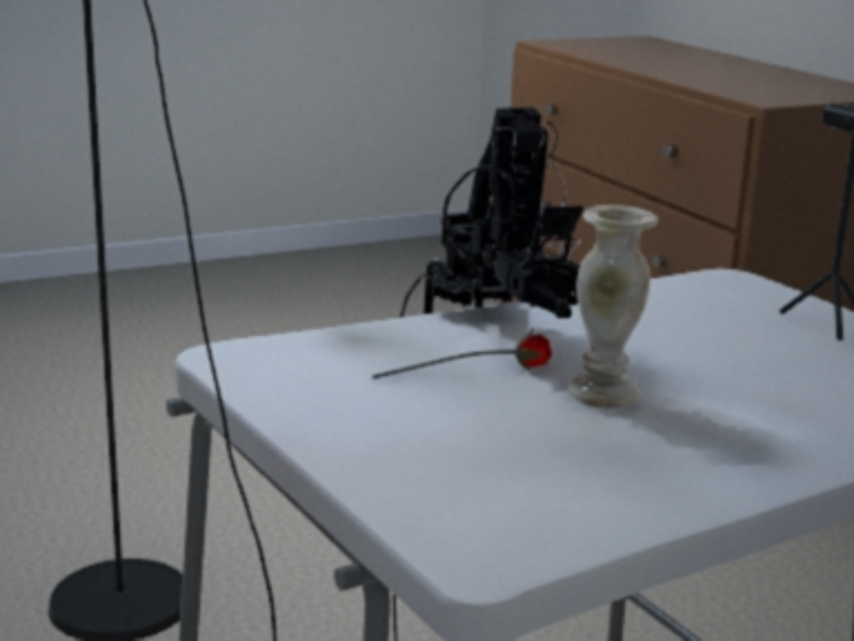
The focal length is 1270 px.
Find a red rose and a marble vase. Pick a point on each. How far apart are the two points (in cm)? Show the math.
Red rose: at (528, 357), depth: about 139.7 cm
Marble vase: at (603, 317), depth: about 128.3 cm
Offset in the image plane: about 8.0 cm
Depth offset = 139.7 - 128.3 = 11.4 cm
Straight-line distance = sqrt(offset in the image plane^2 + depth offset^2) = sqrt(8.0^2 + 11.4^2) = 13.9 cm
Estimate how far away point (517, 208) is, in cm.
149.6
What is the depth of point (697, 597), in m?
2.427
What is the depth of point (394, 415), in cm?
128.6
